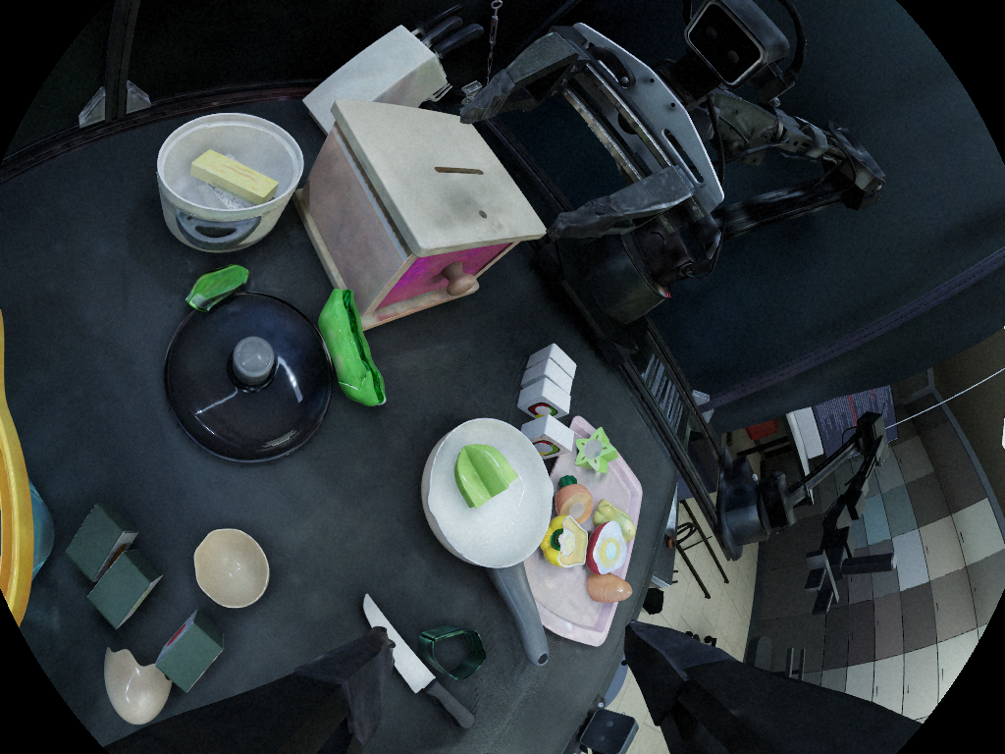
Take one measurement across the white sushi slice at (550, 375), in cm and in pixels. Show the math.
Real size ≈ 4.7 cm
Edges: (525, 372), (570, 378)
Size in pixels = √((570 − 525)² + (378 − 372)²) = 45 px
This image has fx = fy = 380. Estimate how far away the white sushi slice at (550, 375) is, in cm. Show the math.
Distance from the camera = focal length × real size / size in pixels = 380 × 4.7 / 45 = 39.7 cm
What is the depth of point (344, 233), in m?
0.249
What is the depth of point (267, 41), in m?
0.219
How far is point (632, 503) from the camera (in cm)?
42.5
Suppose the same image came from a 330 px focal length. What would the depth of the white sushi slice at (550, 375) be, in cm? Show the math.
Distance from the camera = focal length × real size / size in pixels = 330 × 4.7 / 45 = 34.5 cm
